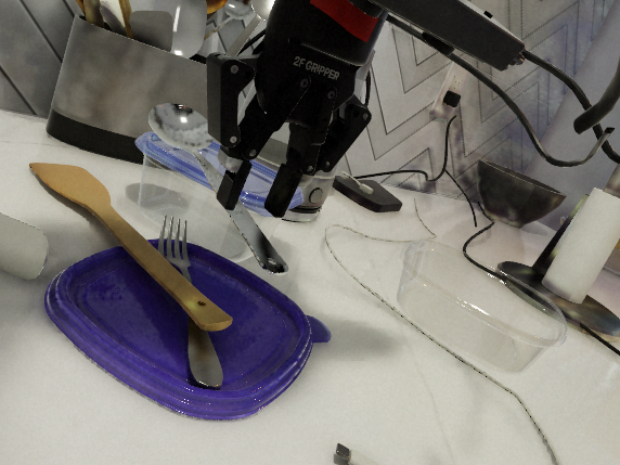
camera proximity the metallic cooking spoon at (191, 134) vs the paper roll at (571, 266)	The metallic cooking spoon.
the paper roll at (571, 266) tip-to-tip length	0.158 metres.
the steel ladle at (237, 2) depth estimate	0.722 metres.
